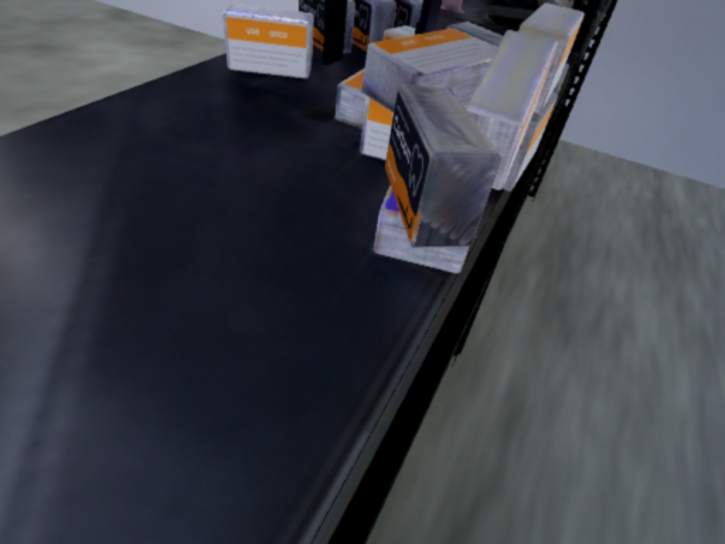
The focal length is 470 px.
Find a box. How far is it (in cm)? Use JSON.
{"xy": [249, 48], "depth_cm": 48.4}
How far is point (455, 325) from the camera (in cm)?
80.6
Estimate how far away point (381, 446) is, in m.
0.627
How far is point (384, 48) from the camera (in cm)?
31.8
